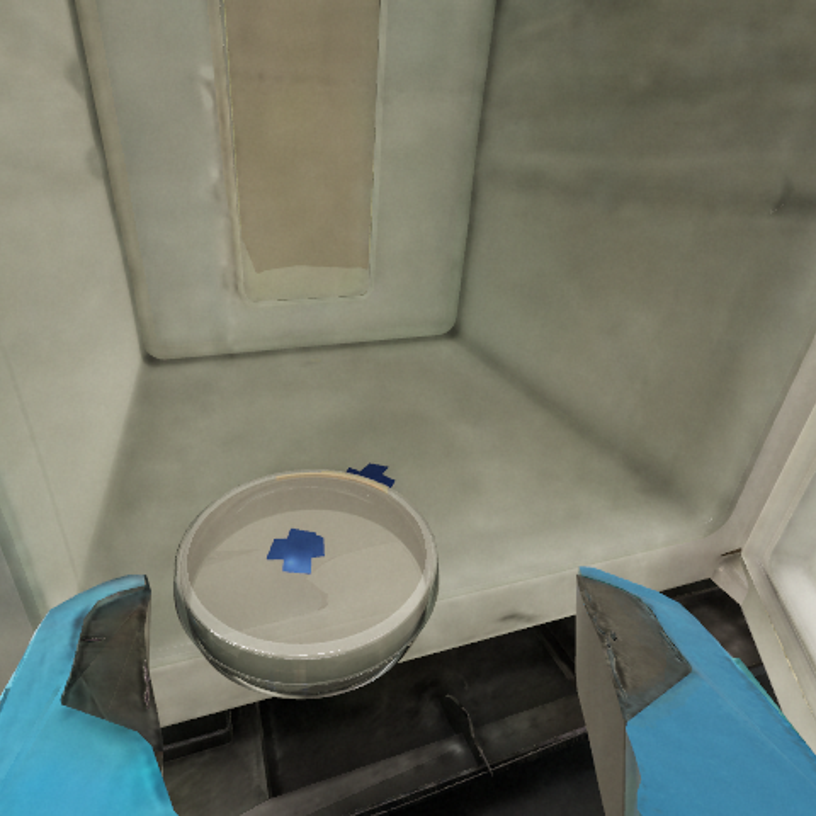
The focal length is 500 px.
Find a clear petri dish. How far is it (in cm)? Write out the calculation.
Location: (298, 595)
Endpoints: (173, 578), (438, 578)
Size in pixels = 438 − 173 = 265 px
True size ≈ 8.7 cm
Depth = focal length × true size ÷ size in pixels = 500 × 8.7 ÷ 265 = 16.4 cm
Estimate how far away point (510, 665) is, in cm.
23.2
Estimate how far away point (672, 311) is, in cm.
23.8
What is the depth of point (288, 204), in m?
0.359
